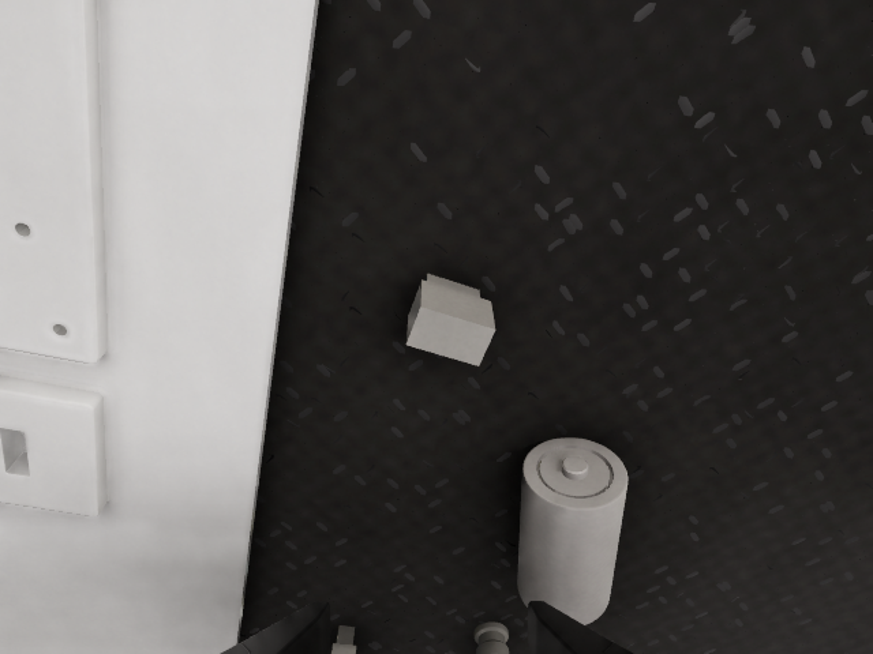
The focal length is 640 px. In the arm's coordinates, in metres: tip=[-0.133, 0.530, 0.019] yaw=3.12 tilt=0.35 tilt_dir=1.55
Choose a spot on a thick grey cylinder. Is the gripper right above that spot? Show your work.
Thick grey cylinder: at (570, 574)
Spot straight below the gripper: (430, 450)
Offset right in the image ≈ 0.046 m
Offset up in the image ≈ -0.023 m
Image right, in the arm's axes = (cos(yaw), sin(yaw)) = (cos(3.12), sin(3.12)) = (-1.000, 0.022)
Image up, in the arm's axes = (-sin(yaw), cos(yaw)) = (-0.022, -1.000)
Move = offset right × image right + offset up × image up = 0.046 × (-1.000, 0.022) + (-0.023) × (-0.022, -1.000) = (-0.045, 0.024) m
New position = tip + move = (-0.133, 0.530) + (-0.045, 0.024) = (-0.178, 0.554) m
Distance to move = √((-0.045)² + 0.024²) = 0.051 m
Lined up (within 0.02 m)? 0.051 ≥ 0.02, so no
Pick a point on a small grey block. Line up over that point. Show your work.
Small grey block: at (441, 305)
Spot straight below the gripper: (430, 450)
Offset right in the image ≈ 0.003 m
Offset up in the image ≈ 0.069 m
Image right, in the arm's axes = (cos(yaw), sin(yaw)) = (cos(3.12), sin(3.12)) = (-1.000, 0.022)
Image up, in the arm's axes = (-sin(yaw), cos(yaw)) = (-0.022, -1.000)
Move = offset right × image right + offset up × image up = 0.003 × (-1.000, 0.022) + 0.069 × (-0.022, -1.000) = (-0.005, -0.069) m
New position = tip + move = (-0.133, 0.530) + (-0.005, -0.069) = (-0.138, 0.461) m
Distance to move = √((-0.005)² + (-0.069)²) = 0.069 m
Lined up before moving (within 0.02 m)? 0.069 ≥ 0.02, so no
